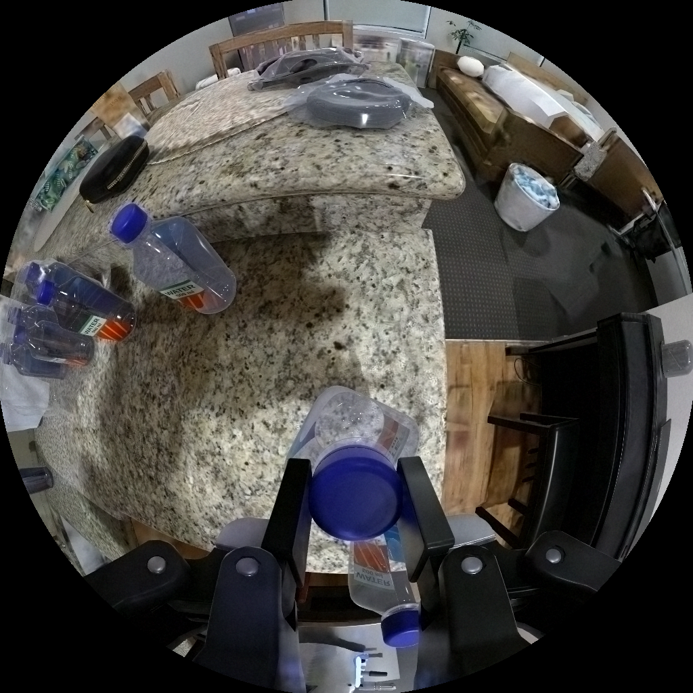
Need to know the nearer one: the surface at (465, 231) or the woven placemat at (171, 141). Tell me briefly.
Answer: The woven placemat at (171, 141) is nearer.
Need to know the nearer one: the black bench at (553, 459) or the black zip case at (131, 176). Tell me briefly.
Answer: The black zip case is nearer.
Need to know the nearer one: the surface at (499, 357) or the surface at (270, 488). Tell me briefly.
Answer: The surface at (270, 488) is nearer.
